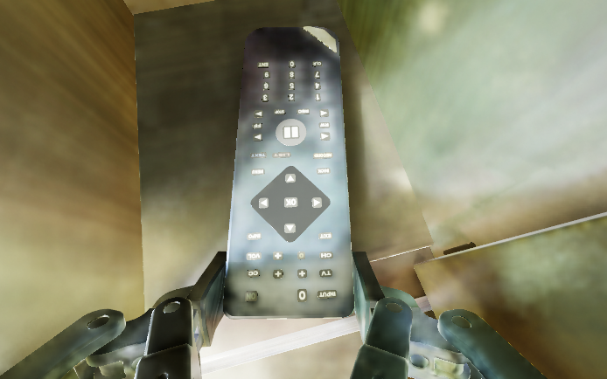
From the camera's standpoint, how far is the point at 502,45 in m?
0.08

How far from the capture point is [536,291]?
0.230ft

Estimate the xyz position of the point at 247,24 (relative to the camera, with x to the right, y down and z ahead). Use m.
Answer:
(-0.044, -0.131, 0.214)

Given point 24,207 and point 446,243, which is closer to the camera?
point 24,207

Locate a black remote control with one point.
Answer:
(299,275)

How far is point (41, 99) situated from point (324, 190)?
0.12 m

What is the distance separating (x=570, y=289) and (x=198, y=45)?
0.803 feet

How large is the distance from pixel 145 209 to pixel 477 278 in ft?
0.57

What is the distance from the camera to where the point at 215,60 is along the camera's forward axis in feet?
0.66

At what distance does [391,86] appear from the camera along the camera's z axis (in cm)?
15.8

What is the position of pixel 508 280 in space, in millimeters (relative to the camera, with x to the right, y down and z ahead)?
(64, 29, 79)

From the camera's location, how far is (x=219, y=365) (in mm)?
137

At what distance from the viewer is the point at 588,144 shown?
6.2 centimetres

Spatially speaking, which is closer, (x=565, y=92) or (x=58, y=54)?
(x=565, y=92)

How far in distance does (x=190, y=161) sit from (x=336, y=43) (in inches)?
4.50

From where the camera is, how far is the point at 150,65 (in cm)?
20.2

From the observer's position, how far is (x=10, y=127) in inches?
3.81

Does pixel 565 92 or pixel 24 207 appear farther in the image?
pixel 24 207
